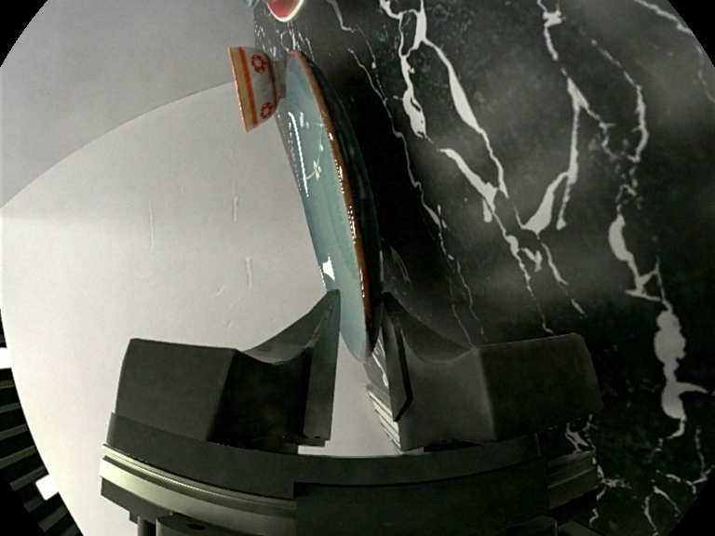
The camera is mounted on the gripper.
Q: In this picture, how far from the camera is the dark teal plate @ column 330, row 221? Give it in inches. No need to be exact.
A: About 10 inches.
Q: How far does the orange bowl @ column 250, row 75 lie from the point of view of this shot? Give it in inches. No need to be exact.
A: About 9 inches.
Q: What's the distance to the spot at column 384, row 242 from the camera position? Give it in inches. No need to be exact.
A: About 7 inches.
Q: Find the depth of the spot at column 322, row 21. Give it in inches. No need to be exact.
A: About 5 inches.
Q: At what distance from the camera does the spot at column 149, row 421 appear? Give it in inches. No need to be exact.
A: About 1 inch.
